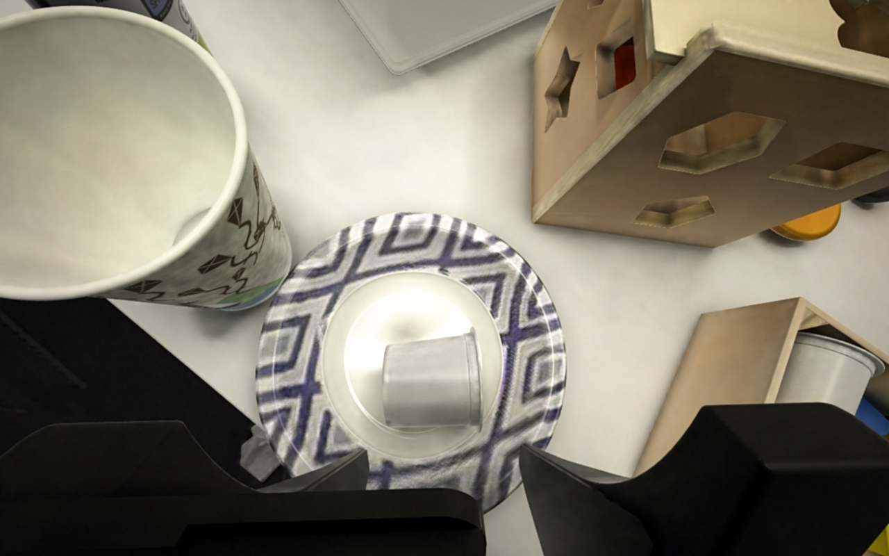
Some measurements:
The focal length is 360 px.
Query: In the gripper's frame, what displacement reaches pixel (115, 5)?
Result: Left: 4.8 inches, up: 6.5 inches, forward: 2.5 inches.
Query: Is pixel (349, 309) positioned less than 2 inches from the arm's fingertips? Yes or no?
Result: No.
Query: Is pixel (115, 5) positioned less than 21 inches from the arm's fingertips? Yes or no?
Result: Yes.
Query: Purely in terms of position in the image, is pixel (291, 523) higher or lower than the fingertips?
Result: Lower.
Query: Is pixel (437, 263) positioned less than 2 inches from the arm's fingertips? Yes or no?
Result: No.
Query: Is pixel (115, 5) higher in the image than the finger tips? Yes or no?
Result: Yes.
